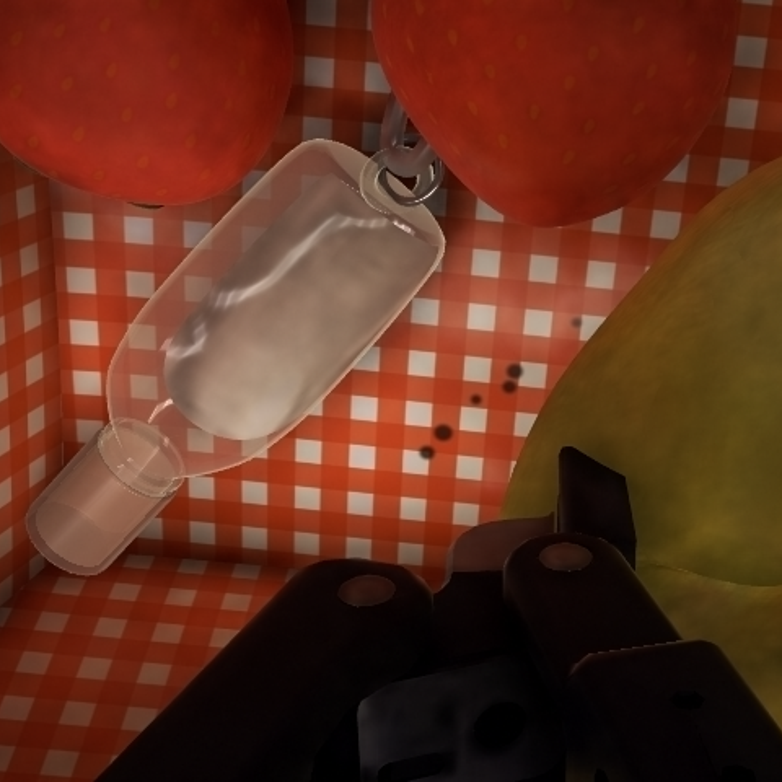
Query: Robot self-check: advance 0.09 meters in gripper direction; still short of the small clear bottle located at (281, 297)?
Result: no
Query: Find how much the small clear bottle located at (281, 297) is above or below the end effector axis, per the wrist camera.
Result: up by 0.003 meters
Query: Is the small clear bottle located at (281, 297) further left than the gripper is?
Result: yes
